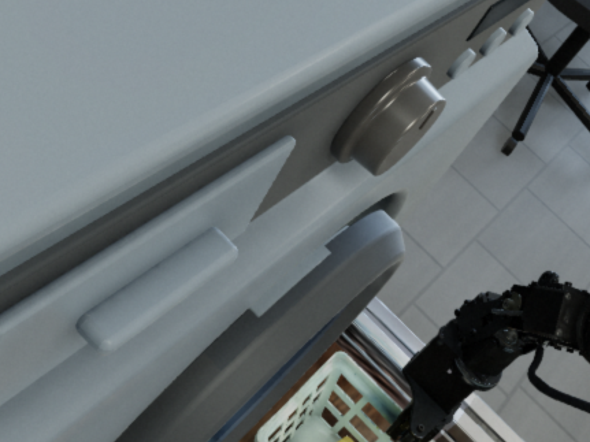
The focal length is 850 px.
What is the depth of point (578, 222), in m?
2.42
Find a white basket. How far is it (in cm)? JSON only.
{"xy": [312, 427], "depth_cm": 67.8}
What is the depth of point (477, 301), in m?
0.60
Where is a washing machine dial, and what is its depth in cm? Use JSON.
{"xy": [374, 141], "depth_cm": 29.7}
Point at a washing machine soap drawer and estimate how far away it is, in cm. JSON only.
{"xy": [104, 288], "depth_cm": 20.8}
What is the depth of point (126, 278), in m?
0.22
